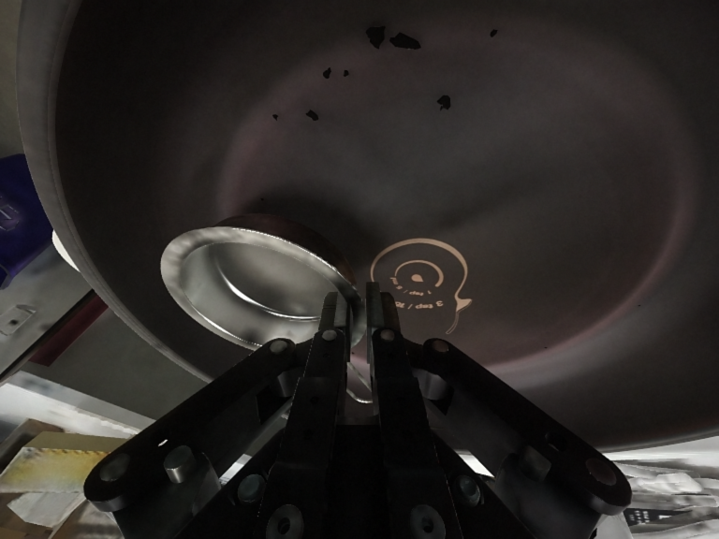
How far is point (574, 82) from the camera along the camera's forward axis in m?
0.09

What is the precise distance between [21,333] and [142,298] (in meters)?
1.55

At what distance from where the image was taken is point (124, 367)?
130.3 cm

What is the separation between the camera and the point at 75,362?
3.863ft

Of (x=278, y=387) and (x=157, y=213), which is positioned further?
(x=157, y=213)

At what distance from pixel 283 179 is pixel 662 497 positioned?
0.55 m

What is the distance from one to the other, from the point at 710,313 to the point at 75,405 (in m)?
0.94

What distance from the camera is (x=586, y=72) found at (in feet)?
0.29

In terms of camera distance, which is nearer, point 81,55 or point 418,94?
point 81,55

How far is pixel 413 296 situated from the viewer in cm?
17.9

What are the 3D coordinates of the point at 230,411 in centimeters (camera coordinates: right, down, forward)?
(-3.8, 4.2, 8.2)

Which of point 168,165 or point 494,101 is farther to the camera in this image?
point 168,165

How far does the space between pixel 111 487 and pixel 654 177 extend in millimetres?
197

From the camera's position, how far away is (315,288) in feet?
0.52

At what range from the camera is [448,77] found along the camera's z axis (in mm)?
96

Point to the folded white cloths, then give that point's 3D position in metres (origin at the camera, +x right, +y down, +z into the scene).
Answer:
(644, 489), at (0.359, 0.277, 0.346)

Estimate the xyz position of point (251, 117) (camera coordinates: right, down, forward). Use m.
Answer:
(-0.045, -0.063, 0.114)

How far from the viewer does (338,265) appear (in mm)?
126
